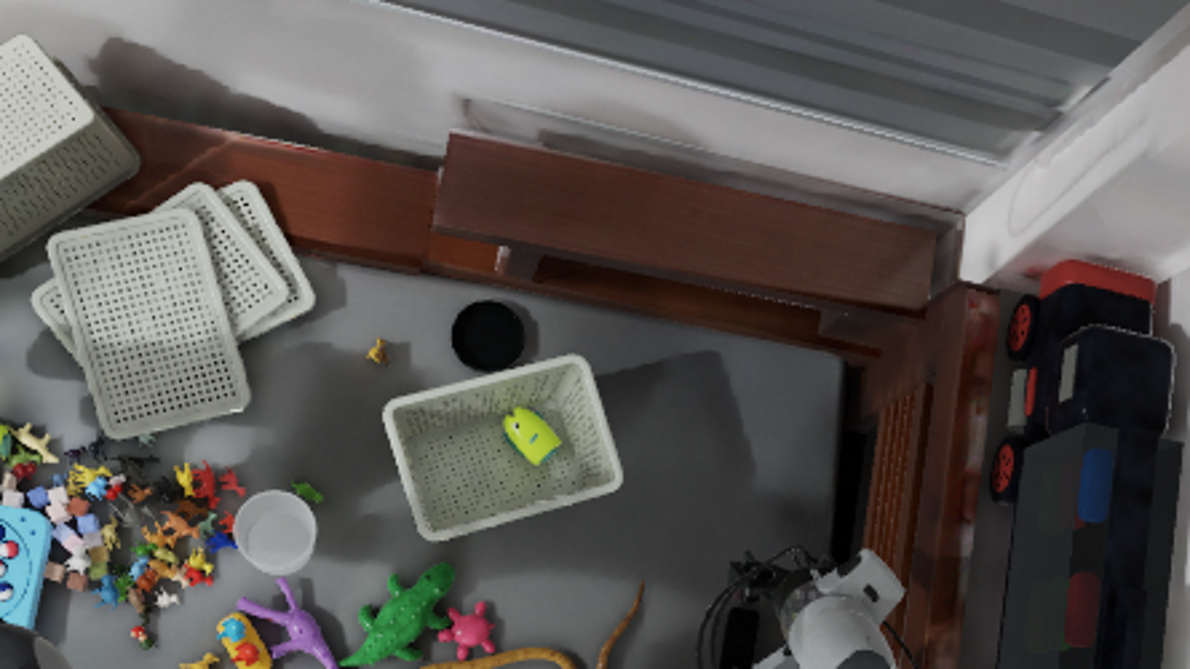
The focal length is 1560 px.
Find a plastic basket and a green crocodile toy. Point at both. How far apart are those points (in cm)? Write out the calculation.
Plastic basket: at (573, 375), depth: about 201.5 cm
Green crocodile toy: at (407, 614), depth: about 198.3 cm
Gap across the image: about 37.0 cm
Depth gap = 201.5 - 198.3 = 3.2 cm
Distance = sqrt(gap across the image^2 + depth gap^2) = sqrt(37.0^2 + 3.2^2) = 37.1 cm
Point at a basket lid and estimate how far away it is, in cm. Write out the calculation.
Pixel: (244, 392)
Edges: (119, 219), (179, 425)
Span in the image = sqrt((179 - 119)^2 + (425 - 219)^2) = 215 px
Real span: about 26.2 cm
Depth = focal length * real span / span in the image = 1560 * 26.2 / 215 = 190.1 cm
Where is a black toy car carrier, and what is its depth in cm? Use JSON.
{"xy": [1073, 579], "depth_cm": 166.8}
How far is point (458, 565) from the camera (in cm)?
204.7
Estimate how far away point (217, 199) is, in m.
1.96
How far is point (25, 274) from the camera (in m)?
1.94
